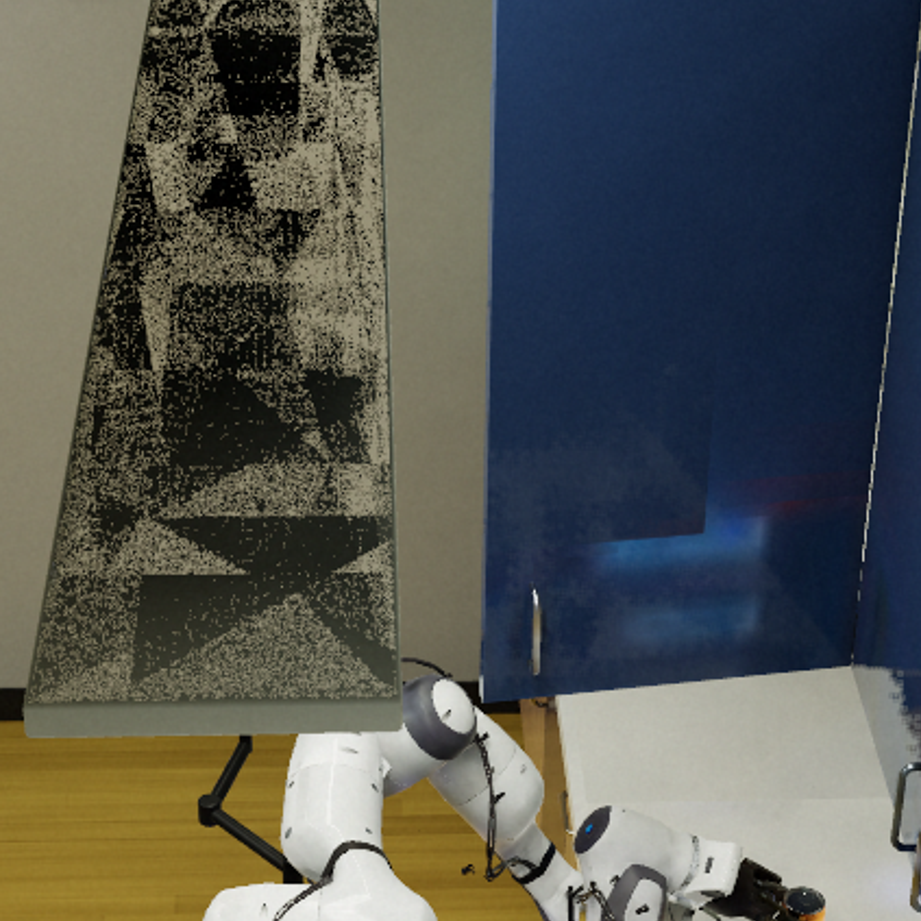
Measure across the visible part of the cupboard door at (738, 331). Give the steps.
Physical size: about 43.7 cm
Edge pixels: (485, 326), (885, 334)
Size in pixels = sqrt((885 - 485)^2 + (334 - 326)^2) = 400 px
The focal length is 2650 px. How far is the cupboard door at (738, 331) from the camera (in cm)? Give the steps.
Depth = focal length * physical size / size in pixels = 2650 * 43.7 / 400 = 289.5 cm
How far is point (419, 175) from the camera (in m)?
4.828
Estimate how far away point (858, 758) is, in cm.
388.8
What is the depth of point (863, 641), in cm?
298.6
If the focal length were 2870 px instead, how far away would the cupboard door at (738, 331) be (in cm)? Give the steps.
Depth = focal length * physical size / size in pixels = 2870 * 43.7 / 400 = 313.5 cm
